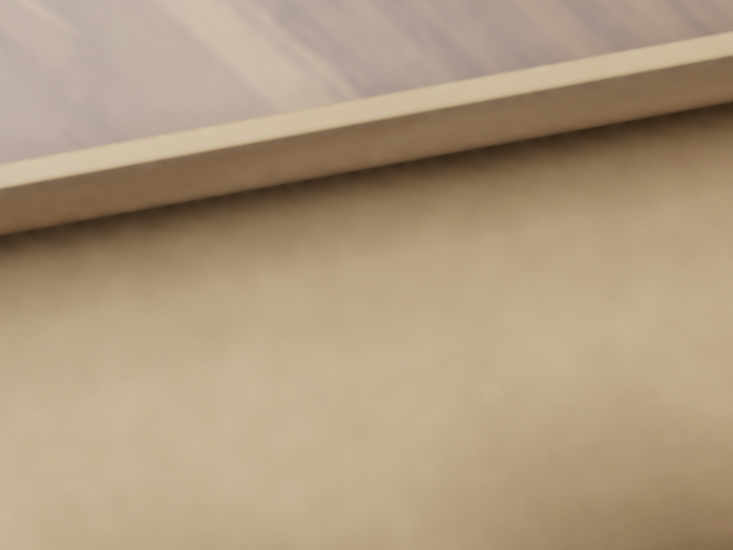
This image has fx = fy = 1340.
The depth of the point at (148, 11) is 22 cm.
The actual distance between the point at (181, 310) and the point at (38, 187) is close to 6 cm.
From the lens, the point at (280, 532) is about 22 cm away.
